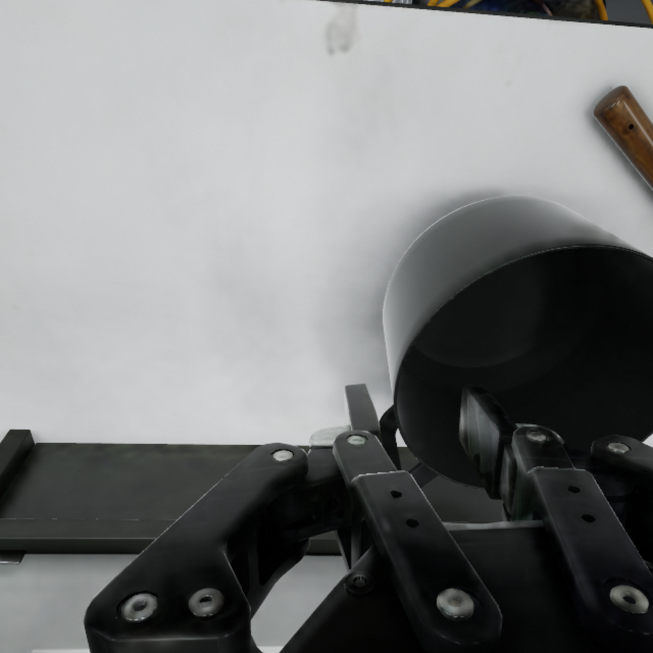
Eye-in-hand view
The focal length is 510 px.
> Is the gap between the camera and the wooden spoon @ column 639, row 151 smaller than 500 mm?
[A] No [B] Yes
[B]
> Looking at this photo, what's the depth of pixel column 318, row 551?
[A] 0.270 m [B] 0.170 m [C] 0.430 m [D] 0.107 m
[A]
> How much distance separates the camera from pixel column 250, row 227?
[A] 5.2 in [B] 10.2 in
[B]
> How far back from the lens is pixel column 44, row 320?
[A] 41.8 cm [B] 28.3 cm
[B]
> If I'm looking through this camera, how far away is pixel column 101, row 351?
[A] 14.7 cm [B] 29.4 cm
[B]
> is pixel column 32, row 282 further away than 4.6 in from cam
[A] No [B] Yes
[B]
